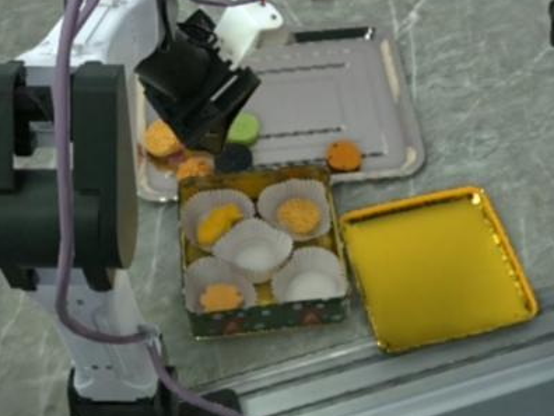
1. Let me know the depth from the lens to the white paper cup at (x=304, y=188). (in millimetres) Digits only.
1014
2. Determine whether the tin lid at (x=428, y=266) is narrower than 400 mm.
yes
